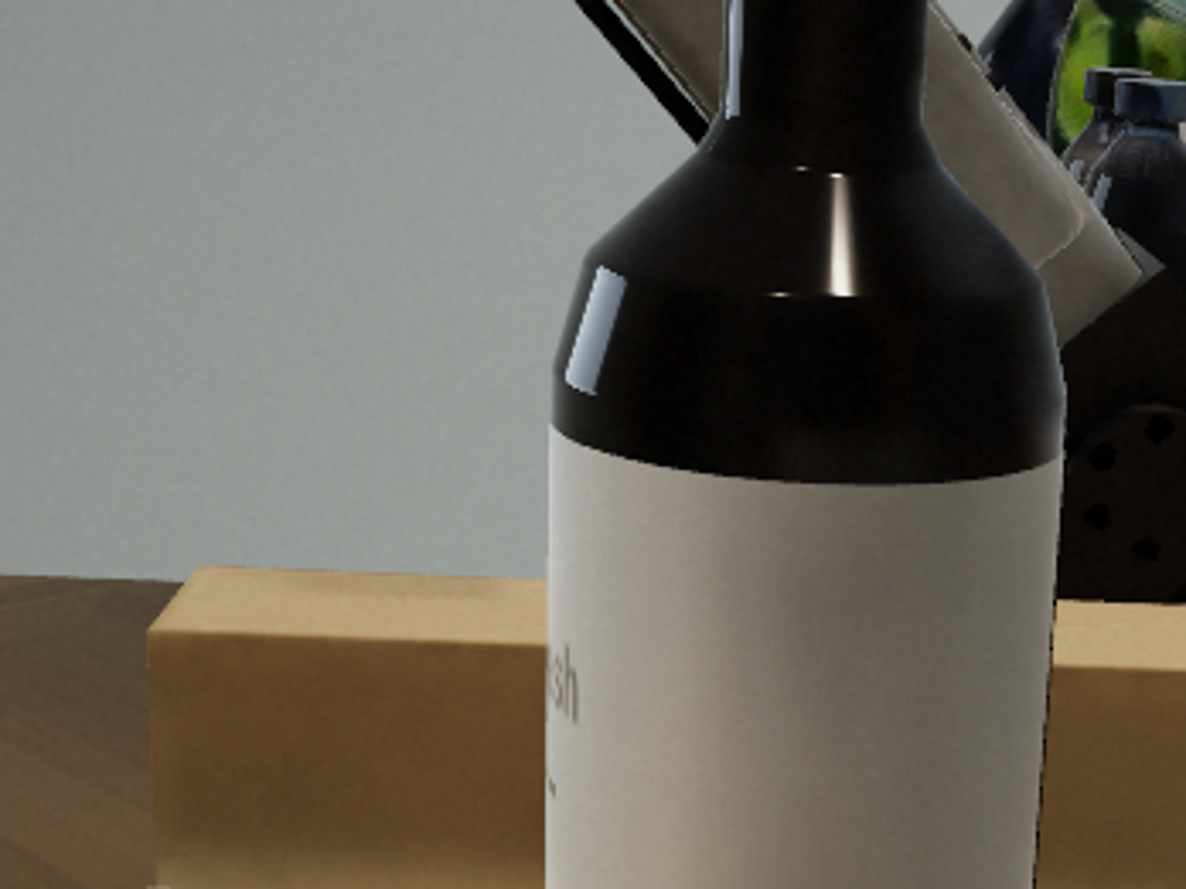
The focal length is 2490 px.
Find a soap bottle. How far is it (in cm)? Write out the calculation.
Location: (768, 778)
Edges: (548, 548), (1059, 554)
Apparent size = √((1059 - 548)² + (554 - 548)²) = 511 px
Physical size ≈ 5.8 cm
Distance from the camera = focal length · physical size / apparent size = 2490 · 5.8 / 511 = 28.3 cm
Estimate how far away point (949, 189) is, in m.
0.280
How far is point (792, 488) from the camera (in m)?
0.265
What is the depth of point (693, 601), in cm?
27.1
